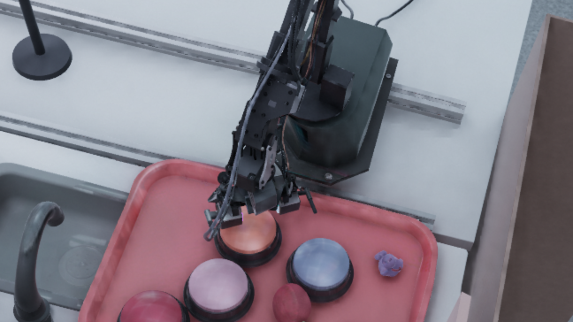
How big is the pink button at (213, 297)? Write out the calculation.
Real span ≈ 8.6 cm
Opposite edges: (194, 317), (243, 268)
Span in the image = √((243 − 194)² + (317 − 268)²) = 69 px
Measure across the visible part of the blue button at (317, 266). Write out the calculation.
Real span ≈ 8.7 cm
Opposite edges: (296, 248), (347, 291)
Span in the image = √((347 − 296)² + (291 − 248)²) = 67 px
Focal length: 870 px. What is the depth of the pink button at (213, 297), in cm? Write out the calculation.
Distance = focal length × real span ÷ span in the image = 870 × 8.6 ÷ 69 = 108.4 cm
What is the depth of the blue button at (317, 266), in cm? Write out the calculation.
Distance = focal length × real span ÷ span in the image = 870 × 8.7 ÷ 67 = 113.0 cm
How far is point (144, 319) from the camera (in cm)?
104.1
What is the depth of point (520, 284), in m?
1.77
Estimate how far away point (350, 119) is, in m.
1.15
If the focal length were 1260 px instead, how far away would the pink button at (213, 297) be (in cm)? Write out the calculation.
Distance = focal length × real span ÷ span in the image = 1260 × 8.6 ÷ 69 = 157.0 cm
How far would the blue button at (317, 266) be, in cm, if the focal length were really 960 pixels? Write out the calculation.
Distance = focal length × real span ÷ span in the image = 960 × 8.7 ÷ 67 = 124.7 cm
